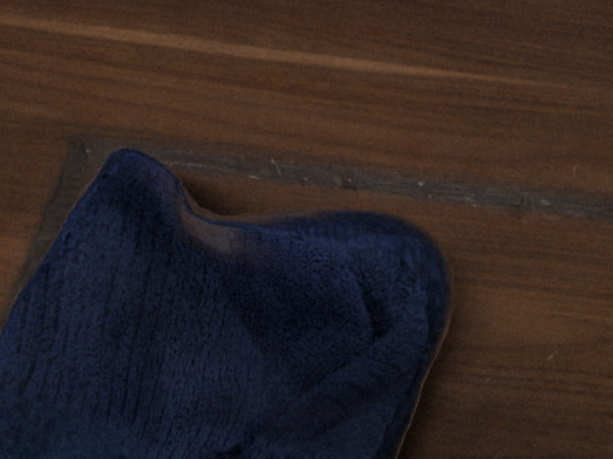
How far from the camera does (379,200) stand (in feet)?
1.336

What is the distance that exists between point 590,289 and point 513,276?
48mm

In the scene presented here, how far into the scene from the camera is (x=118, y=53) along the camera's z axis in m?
0.477

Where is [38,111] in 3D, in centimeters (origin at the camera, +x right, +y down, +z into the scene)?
(-18.4, -8.1, 45.8)

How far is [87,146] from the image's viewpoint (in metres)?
0.443

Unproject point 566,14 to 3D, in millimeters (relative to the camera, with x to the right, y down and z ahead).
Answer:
(202, -166, 466)

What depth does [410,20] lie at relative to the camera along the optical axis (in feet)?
1.553

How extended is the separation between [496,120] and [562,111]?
0.159ft

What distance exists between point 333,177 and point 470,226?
0.097 meters

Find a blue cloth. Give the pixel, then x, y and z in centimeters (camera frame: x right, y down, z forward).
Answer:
(288, 320), at (-0.8, 4.6, 31.2)

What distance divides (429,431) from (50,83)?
0.356m

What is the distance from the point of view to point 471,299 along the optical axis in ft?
1.220

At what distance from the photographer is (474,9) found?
474 millimetres

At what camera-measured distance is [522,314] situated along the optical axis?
0.365 meters

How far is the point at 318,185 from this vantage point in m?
0.416
